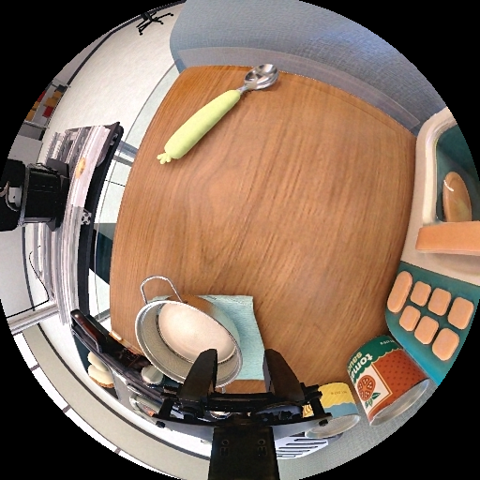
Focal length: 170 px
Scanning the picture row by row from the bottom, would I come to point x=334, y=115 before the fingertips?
no

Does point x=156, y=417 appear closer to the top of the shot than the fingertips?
no

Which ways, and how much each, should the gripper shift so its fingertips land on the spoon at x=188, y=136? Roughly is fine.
4 centimeters left, then 18 centimeters up, then 2 centimeters forward

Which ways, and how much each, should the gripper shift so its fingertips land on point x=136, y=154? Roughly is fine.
12 centimeters left, then 19 centimeters up, then 5 centimeters forward

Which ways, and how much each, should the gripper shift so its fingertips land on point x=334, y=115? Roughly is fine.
9 centimeters right, then 21 centimeters up, then 2 centimeters forward

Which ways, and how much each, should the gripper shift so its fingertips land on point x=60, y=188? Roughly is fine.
29 centimeters left, then 17 centimeters up, then 6 centimeters forward

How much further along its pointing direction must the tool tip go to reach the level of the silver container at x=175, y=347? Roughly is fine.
3 centimeters

